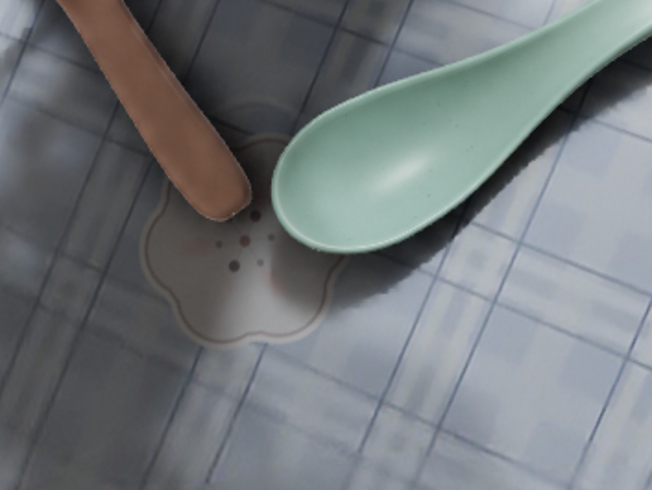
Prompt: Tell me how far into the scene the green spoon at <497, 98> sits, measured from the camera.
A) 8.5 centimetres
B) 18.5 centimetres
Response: B) 18.5 centimetres

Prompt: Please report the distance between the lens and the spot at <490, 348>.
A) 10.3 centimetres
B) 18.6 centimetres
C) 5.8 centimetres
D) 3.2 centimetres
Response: B) 18.6 centimetres

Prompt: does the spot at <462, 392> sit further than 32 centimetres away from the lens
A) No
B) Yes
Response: A) No

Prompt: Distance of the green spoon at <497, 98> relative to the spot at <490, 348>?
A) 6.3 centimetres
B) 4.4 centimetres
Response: A) 6.3 centimetres

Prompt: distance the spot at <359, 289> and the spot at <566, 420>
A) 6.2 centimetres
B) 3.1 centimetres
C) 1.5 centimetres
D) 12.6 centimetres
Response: A) 6.2 centimetres

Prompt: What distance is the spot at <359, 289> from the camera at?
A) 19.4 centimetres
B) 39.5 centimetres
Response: A) 19.4 centimetres

